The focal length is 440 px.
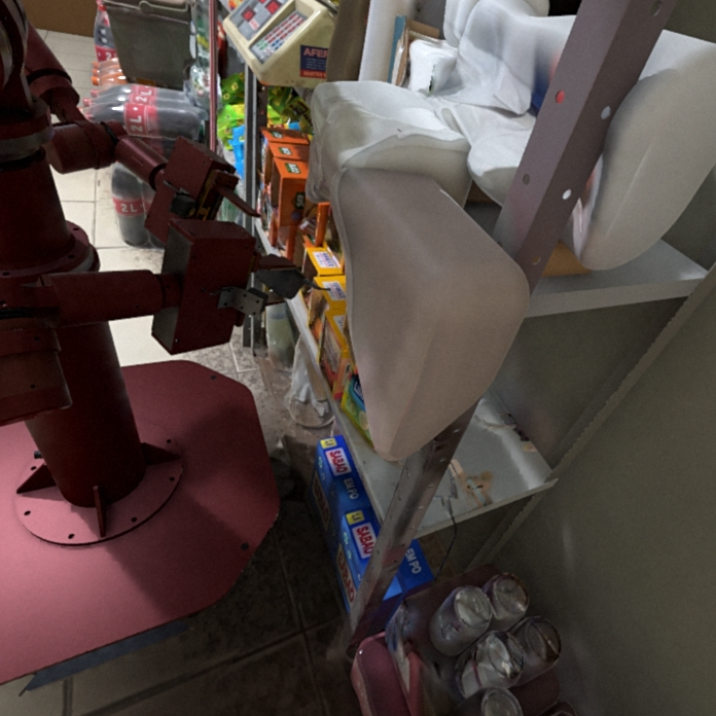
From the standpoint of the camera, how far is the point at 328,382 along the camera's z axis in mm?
777

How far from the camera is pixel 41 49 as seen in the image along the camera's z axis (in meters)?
0.676

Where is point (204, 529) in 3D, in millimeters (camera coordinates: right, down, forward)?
(-262, 299, 846)

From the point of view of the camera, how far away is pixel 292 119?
59.19 inches

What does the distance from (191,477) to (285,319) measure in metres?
0.501

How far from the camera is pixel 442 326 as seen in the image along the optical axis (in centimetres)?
24.7

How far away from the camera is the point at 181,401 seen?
1034 millimetres

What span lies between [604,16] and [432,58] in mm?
212

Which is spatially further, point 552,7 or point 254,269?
point 254,269

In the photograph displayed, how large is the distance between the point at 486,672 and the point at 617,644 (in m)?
0.227

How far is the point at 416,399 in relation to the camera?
280 millimetres

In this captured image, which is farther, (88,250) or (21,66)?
(88,250)

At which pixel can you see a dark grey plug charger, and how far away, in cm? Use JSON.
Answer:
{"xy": [290, 287], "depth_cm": 58.6}

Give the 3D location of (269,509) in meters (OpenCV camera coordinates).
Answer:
(-0.159, 0.283, 0.883)

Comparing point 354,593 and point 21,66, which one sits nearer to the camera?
point 21,66

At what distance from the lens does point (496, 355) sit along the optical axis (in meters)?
0.275

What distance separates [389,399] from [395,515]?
0.326 meters

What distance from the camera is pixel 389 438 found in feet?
0.992
